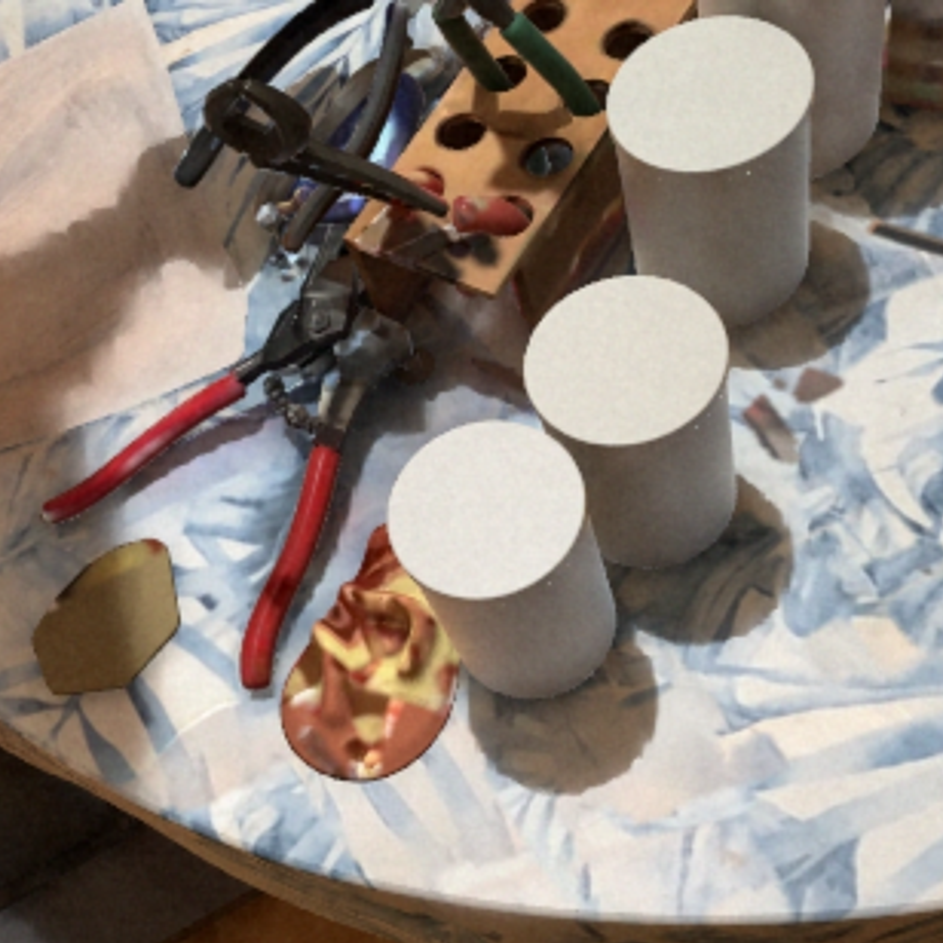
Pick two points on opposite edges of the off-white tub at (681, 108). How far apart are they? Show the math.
Physical span ≈ 7.4 cm
Edges: (621, 171), (808, 171)
Apparent span = 808 − 621 = 187 px
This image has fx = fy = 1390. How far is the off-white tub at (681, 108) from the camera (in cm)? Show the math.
Depth = focal length × physical span ÷ apparent span = 1390 × 7.4 ÷ 187 = 55.0 cm
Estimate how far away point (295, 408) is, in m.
0.653
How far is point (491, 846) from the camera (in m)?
0.567
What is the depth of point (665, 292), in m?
0.520
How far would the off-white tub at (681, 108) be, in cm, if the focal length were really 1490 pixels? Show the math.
Depth = focal length × physical span ÷ apparent span = 1490 × 7.4 ÷ 187 = 59.0 cm
